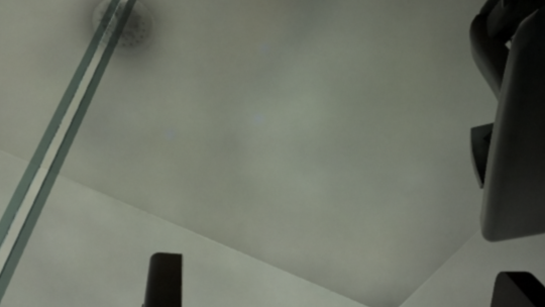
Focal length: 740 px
Would you need to slide right to line up with the spot at (519,53)? Reply YES or NO. Answer: YES
By how much should the gripper move forward to bring its tips level with the spot at (519,53)? [inches] Answer: around 6.4in
For alignment with the spot at (519,53), how much vertical motion in the tool frame does the gripper need? [inches] Answer: up by 1.2in
